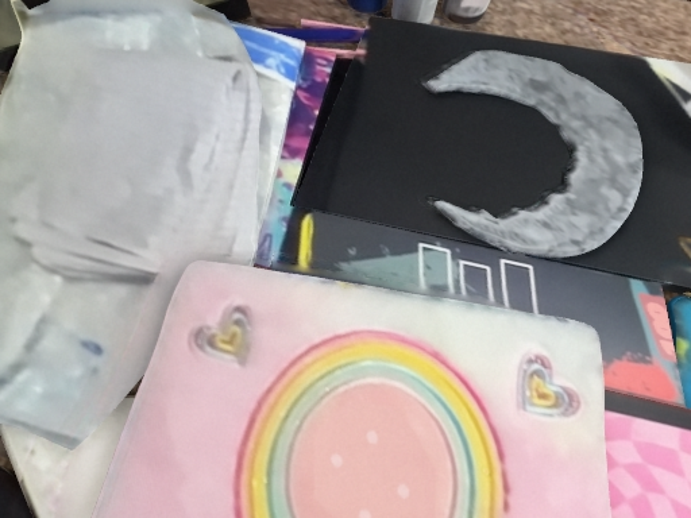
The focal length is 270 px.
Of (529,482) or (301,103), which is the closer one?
(529,482)

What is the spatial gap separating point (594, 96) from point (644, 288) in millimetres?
149

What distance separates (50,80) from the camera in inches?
7.36

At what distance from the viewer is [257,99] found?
7.20 inches

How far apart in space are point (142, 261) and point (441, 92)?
0.792ft

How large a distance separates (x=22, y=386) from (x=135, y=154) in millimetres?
140

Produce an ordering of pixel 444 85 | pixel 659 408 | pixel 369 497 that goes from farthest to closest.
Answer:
1. pixel 444 85
2. pixel 659 408
3. pixel 369 497

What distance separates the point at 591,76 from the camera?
21.5cm

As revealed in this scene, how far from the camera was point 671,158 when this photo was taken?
193 millimetres

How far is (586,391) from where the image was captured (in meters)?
0.128

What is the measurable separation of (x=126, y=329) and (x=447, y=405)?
17.5 centimetres

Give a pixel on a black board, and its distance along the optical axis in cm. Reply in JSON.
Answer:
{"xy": [548, 147], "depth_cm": 19.6}

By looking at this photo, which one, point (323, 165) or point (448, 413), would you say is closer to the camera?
point (448, 413)

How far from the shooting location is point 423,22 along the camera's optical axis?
0.243 meters

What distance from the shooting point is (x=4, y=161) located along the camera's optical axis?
17.9 centimetres

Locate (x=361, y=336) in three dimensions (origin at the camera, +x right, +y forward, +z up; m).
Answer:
(0.008, 0.133, -0.039)

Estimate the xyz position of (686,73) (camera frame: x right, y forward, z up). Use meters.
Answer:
(0.277, 0.216, 0.151)

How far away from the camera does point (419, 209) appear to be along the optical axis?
18.1 centimetres
